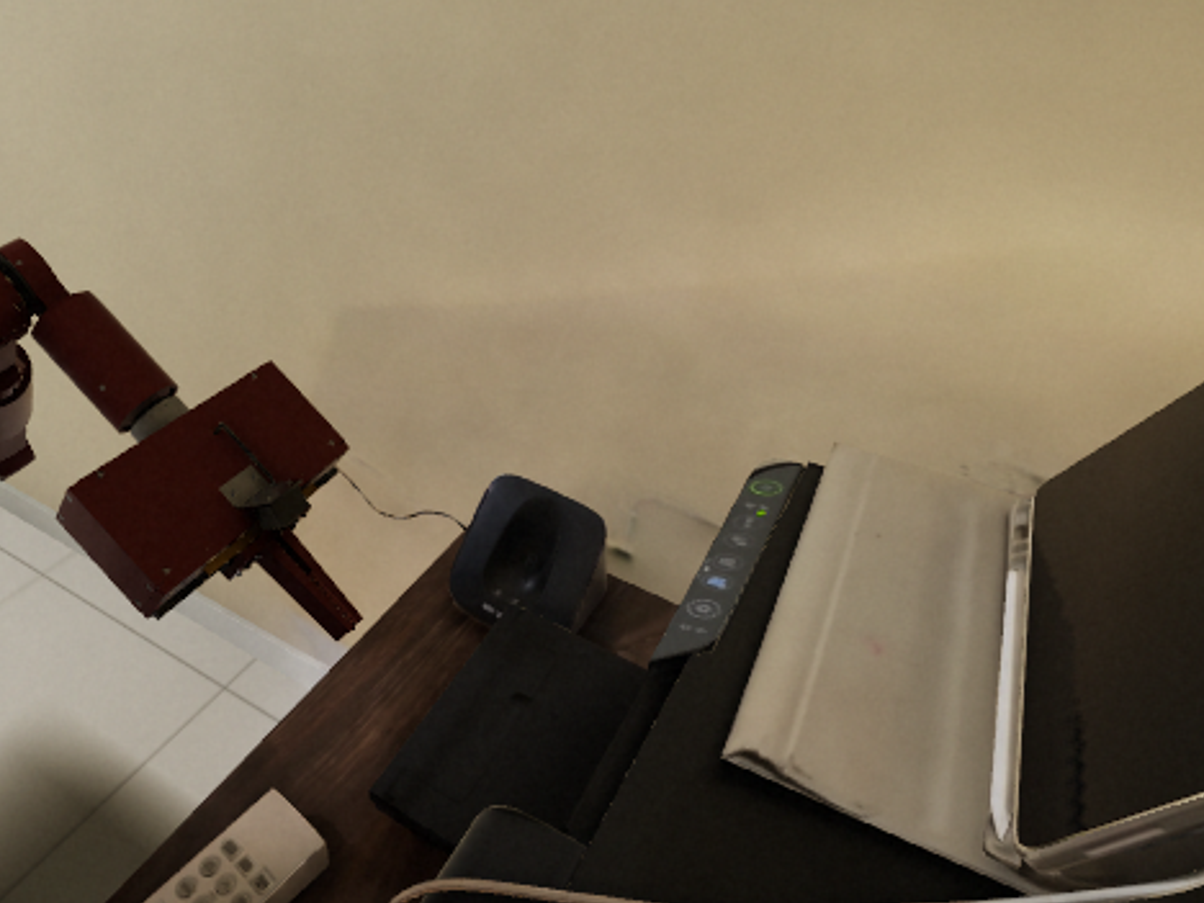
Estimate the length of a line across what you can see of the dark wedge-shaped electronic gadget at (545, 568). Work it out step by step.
Real size: about 11.8 cm
Edges: (465, 532), (604, 595)
Size in the image = sqrt((604 - 465)^2 + (595 - 532)^2) = 153 px
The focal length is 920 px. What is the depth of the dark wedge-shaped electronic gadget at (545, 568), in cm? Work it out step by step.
Depth = focal length * real size / size in the image = 920 * 11.8 / 153 = 71.0 cm
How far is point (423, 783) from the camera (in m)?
0.544
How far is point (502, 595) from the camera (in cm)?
69.2
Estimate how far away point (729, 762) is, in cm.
40.7
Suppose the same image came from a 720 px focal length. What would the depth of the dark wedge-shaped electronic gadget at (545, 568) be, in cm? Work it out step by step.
Depth = focal length * real size / size in the image = 720 * 11.8 / 153 = 55.5 cm
